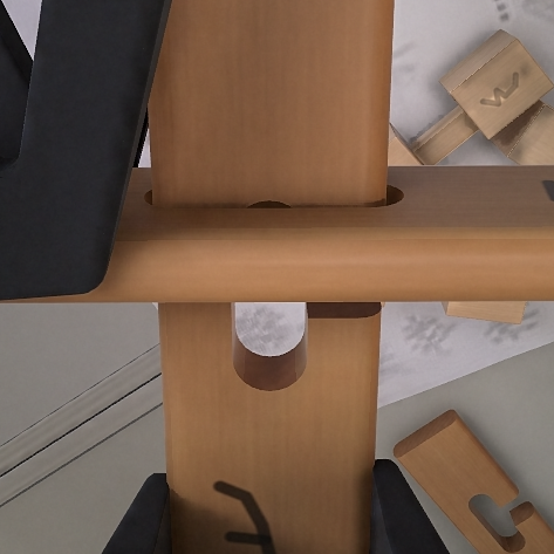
In the left-right direction, the slotted wood stick at 458,457 is displaced from the claw by 0.066m right.
Measured at the fingertips, my distance to the square key bar at 486,82 is 0.161m.
The fingertips would draw level with the slotted wood stick at 458,457 after a forward move of 0.129m.
